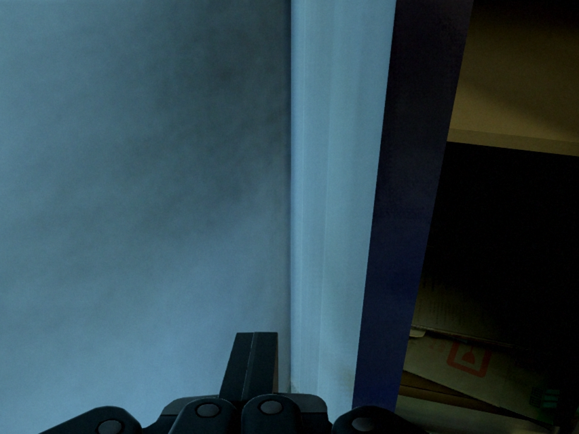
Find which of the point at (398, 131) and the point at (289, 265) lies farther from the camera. Between the point at (398, 131) and the point at (289, 265), the more distant from the lens is the point at (289, 265).
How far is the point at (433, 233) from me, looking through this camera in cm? The distance between the lens and the point at (433, 233) is 113.9 cm.
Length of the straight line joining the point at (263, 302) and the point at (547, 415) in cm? Between the point at (263, 302) and the point at (547, 415), the distance is 49.1 cm.
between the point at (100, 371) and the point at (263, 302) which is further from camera Seen from the camera, of the point at (100, 371) and the point at (263, 302) the further one is the point at (263, 302).
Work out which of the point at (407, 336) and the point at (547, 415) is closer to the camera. Weighing the point at (407, 336) against the point at (547, 415) for camera distance, the nearer is the point at (407, 336).
